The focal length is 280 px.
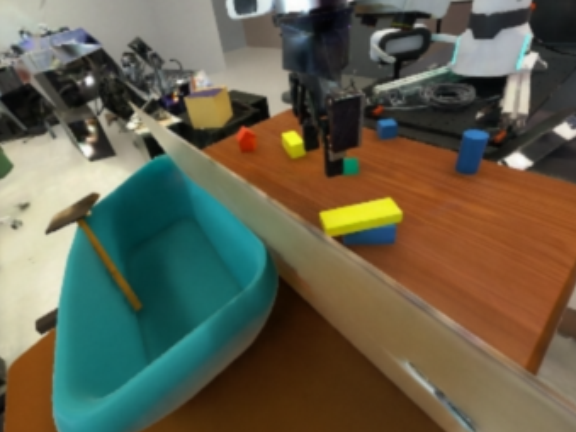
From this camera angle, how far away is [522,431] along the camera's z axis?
0.151 meters

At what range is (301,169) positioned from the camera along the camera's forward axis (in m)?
0.501

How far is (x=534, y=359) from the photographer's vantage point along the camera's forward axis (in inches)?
10.46

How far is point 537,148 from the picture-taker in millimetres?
524

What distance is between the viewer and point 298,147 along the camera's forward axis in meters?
0.518

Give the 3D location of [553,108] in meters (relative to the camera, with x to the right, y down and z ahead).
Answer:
(0.590, -0.256, 0.650)

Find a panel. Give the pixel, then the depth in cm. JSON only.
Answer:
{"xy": [508, 398], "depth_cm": 13.5}

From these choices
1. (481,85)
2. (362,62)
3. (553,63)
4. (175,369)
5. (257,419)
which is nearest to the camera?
(175,369)

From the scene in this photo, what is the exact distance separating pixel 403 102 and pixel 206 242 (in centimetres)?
61.7

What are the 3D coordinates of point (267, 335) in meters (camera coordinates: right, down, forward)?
(-0.037, 0.167, 0.440)

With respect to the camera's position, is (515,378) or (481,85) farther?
(481,85)

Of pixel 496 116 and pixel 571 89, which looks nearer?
pixel 496 116

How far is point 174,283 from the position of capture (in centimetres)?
51.5

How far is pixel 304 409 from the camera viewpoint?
376 millimetres

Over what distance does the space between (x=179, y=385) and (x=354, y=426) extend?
20.8 centimetres

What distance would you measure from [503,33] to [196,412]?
3.092 ft

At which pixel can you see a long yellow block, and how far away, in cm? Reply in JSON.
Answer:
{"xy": [372, 211], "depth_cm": 33.9}

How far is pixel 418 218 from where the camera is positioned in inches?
15.20

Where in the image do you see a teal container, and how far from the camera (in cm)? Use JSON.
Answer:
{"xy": [162, 342], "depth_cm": 44.0}

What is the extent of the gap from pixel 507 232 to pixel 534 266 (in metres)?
0.048
